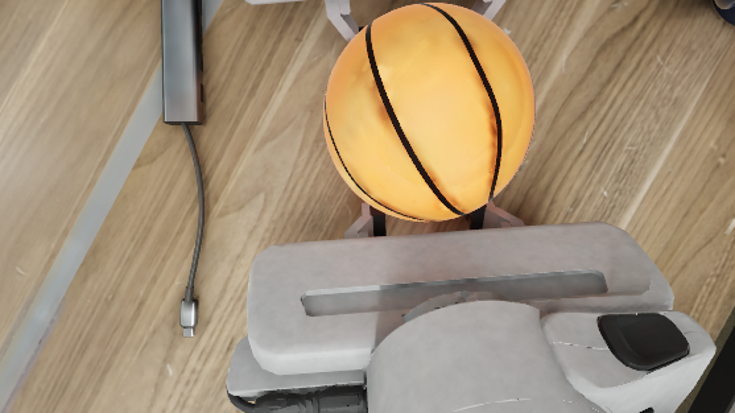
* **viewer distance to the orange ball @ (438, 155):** 0.190 meters
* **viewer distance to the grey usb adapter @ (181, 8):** 0.313 meters
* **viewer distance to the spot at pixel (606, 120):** 0.318 meters
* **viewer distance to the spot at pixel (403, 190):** 0.205 meters
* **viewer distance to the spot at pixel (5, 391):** 0.317 meters
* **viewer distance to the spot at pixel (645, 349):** 0.141 meters
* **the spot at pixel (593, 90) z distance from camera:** 0.319 meters
